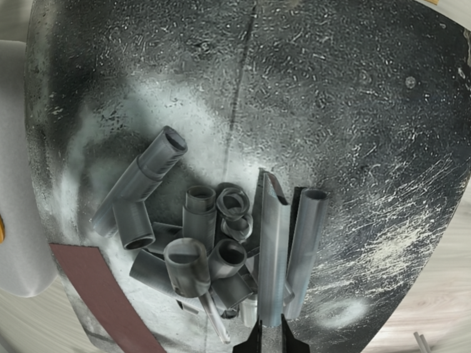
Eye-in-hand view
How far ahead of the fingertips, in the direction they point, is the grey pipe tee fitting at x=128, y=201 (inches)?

Roughly 1.8 in.

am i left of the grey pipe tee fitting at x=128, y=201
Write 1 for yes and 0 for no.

0

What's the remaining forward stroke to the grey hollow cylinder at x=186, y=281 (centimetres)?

Roughly 2.8 cm.

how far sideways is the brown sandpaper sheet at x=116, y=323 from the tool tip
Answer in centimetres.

22.7 cm to the left.

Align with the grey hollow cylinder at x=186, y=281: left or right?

Left.

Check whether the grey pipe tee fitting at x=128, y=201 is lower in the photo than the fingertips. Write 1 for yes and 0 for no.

0.

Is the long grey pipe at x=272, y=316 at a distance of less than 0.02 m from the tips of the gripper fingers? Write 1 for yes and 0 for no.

0

